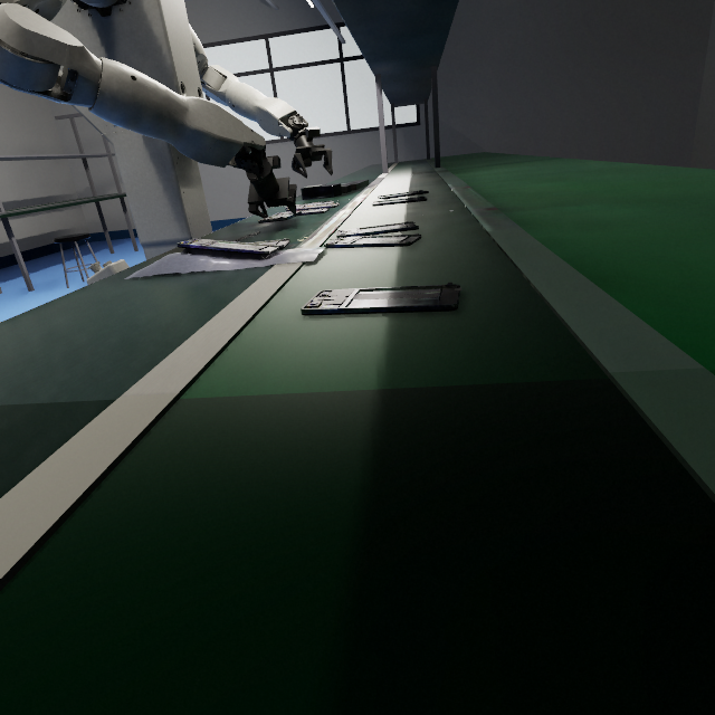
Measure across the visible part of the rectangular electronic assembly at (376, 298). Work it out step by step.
Real span ≈ 16.1 cm
Opposite edges: (307, 301), (459, 296)
Span in the image = √((459 - 307)² + (301 - 296)²) = 152 px
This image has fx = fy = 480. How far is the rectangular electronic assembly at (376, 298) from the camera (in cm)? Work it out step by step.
Distance = focal length × real span / span in the image = 480 × 16.1 / 152 = 50.8 cm
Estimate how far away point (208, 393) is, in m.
0.361
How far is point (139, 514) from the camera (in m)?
0.240
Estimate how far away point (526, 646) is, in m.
0.157
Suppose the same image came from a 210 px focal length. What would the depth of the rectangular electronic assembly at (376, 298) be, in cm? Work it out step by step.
Distance = focal length × real span / span in the image = 210 × 16.1 / 152 = 22.2 cm
